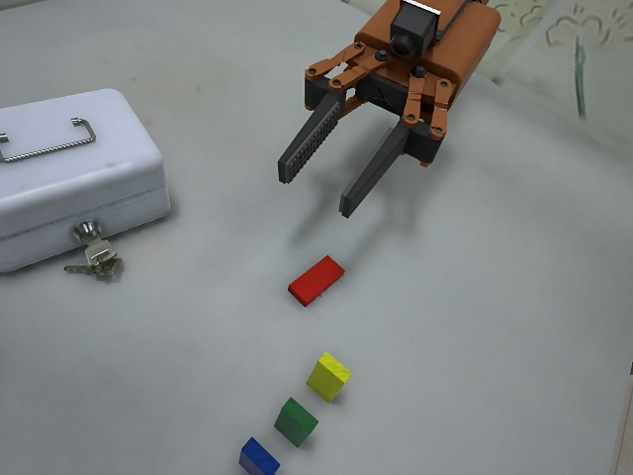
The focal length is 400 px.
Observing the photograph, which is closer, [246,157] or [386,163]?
[386,163]

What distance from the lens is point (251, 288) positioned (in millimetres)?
290

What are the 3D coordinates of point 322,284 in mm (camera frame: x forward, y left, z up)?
(294, -5, -34)

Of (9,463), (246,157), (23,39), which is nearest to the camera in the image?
(9,463)

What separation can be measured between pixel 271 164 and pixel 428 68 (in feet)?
0.518

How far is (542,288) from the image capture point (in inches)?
13.41

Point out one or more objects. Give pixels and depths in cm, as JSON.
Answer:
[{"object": "blue domino", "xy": [259, 464], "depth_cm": 18.8}, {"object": "green domino", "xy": [304, 423], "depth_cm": 20.2}, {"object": "silver cash box key", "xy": [104, 264], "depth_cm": 27.3}, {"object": "yellow domino", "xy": [328, 376], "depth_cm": 22.6}, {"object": "red domino", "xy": [304, 288], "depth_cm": 28.9}]

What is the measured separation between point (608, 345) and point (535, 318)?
0.198ft

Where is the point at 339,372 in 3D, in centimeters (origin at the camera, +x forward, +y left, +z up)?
(22.1, -1.3, -7.4)

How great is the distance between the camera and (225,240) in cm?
31.0

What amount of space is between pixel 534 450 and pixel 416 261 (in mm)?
150

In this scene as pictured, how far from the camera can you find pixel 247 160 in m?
0.366

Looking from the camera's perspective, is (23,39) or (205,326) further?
(23,39)

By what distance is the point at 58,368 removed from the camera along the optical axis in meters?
0.235

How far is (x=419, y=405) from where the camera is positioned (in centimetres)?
26.2

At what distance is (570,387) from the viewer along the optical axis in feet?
0.951

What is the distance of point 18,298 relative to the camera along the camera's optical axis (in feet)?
0.836

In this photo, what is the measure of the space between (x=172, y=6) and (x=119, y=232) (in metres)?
0.358
